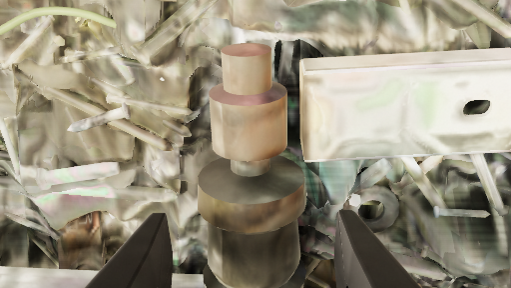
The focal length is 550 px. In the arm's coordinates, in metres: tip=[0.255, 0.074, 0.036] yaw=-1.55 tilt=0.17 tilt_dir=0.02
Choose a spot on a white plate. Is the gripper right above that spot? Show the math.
White plate: pixel (411, 107)
Spot straight below the gripper: (252, 200)
Gap right in the image ≈ 0.031 m
Gap up in the image ≈ 0.026 m
Image right, in the arm's axes = (cos(yaw), sin(yaw)) = (cos(-1.55), sin(-1.55)) = (0.021, -1.000)
Image up, in the arm's axes = (-sin(yaw), cos(yaw)) = (1.000, 0.021)
Move = gap right * image right + gap up * image up = 0.031 * (0.021, -1.000) + 0.026 * (1.000, 0.021) = (0.027, -0.030) m
Goal = tip + move = (0.255, 0.074) + (0.027, -0.030) = (0.282, 0.044) m
Distance to move = sqrt(0.027^2 + (-0.030)^2) = 0.040 m
Lined up (within 0.02 m)? 0.040 >= 0.02, so no
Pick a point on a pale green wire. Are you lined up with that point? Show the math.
Pale green wire: pixel (46, 10)
Spot straight below the gripper: (252, 200)
Gap right in the image ≈ -0.043 m
Gap up in the image ≈ 0.041 m
Image right, in the arm's axes = (cos(yaw), sin(yaw)) = (cos(-1.55), sin(-1.55)) = (0.021, -1.000)
Image up, in the arm's axes = (-sin(yaw), cos(yaw)) = (1.000, 0.021)
Move = gap right * image right + gap up * image up = -0.043 * (0.021, -1.000) + 0.041 * (1.000, 0.021) = (0.040, 0.044) m
Goal = tip + move = (0.255, 0.074) + (0.040, 0.044) = (0.295, 0.118) m
Distance to move = sqrt(0.040^2 + 0.044^2) = 0.059 m
Lined up (within 0.02 m)? 0.059 >= 0.02, so no
